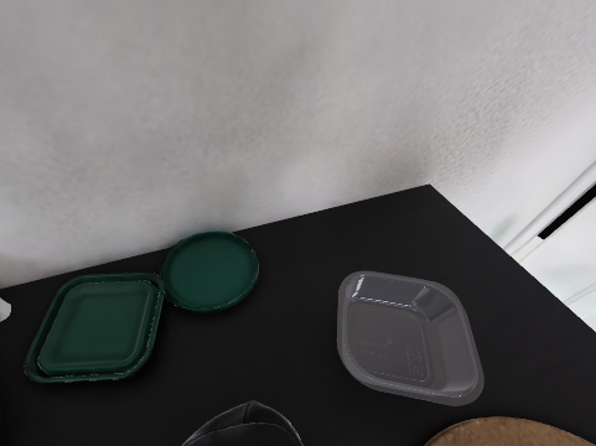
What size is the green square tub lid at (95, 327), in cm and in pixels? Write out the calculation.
True size ≈ 9.2 cm
Opposite edges: (39, 327), (157, 327)
Size in the image = 157 − 39 = 118 px
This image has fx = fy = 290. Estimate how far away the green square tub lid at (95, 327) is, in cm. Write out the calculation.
Distance = focal length × true size ÷ size in the image = 290 × 9.2 ÷ 118 = 22.6 cm
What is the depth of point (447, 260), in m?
0.274
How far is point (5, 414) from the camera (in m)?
0.195
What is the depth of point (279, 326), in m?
0.233
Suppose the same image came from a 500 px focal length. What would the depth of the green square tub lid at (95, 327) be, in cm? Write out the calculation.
Distance = focal length × true size ÷ size in the image = 500 × 9.2 ÷ 118 = 39.0 cm
